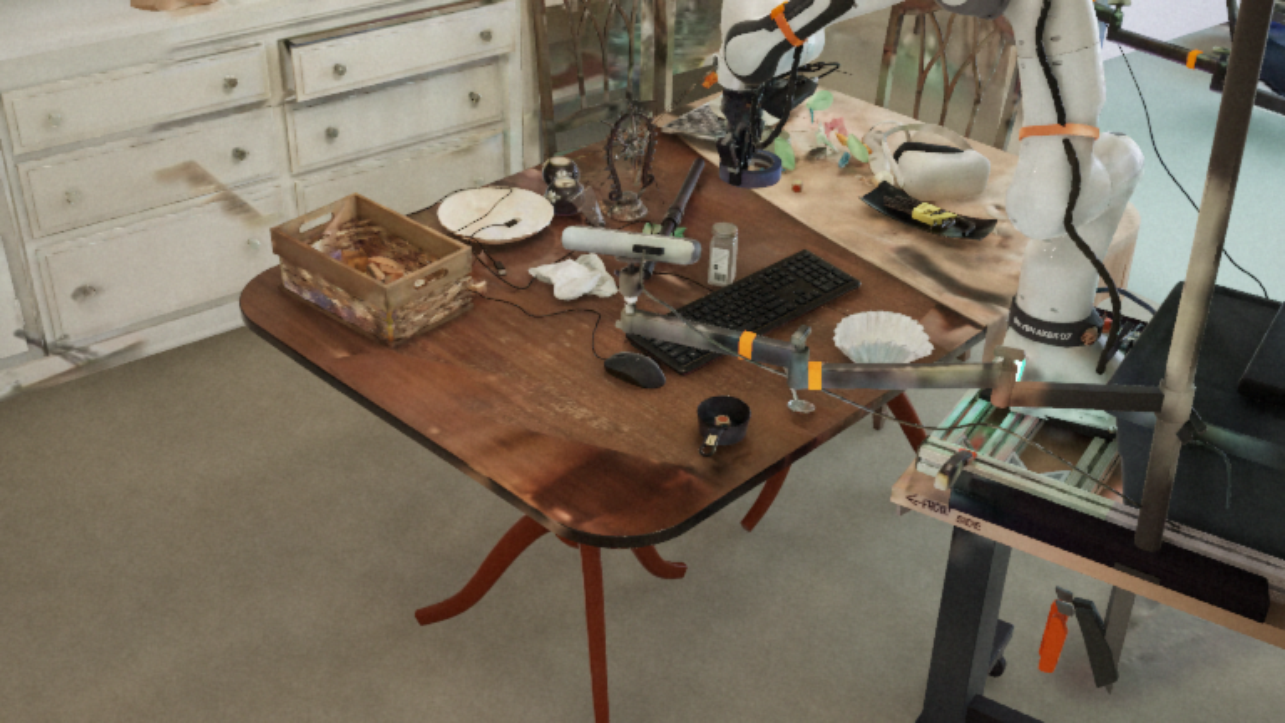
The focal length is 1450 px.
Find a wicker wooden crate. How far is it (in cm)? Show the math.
Position in the image: (390, 323)
Opposite edges: (277, 225), (462, 312)
Apparent size = sqrt((462 - 277)^2 + (312 - 225)^2) = 204 px
True size: about 35.3 cm
Distance = focal length * true size / apparent size = 1450 * 35.3 / 204 = 250.9 cm
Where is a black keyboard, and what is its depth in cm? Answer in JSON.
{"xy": [798, 271], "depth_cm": 259.5}
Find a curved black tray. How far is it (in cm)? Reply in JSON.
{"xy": [982, 231], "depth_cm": 274.5}
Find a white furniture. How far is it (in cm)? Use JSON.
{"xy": [101, 268], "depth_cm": 358.9}
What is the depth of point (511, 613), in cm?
297.0
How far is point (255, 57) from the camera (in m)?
3.60
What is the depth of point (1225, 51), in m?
2.21
